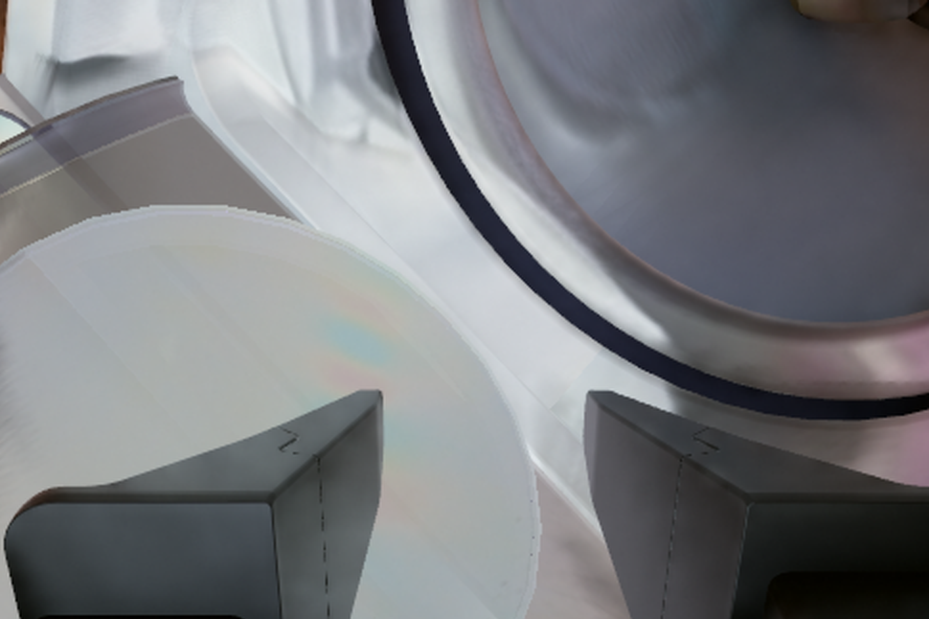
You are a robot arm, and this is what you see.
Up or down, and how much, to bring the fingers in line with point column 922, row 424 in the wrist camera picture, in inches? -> 1.7 inches down
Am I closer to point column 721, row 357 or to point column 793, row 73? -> point column 721, row 357
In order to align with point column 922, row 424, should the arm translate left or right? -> right
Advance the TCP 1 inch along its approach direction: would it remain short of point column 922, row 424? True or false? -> true
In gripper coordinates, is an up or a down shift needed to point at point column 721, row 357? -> down
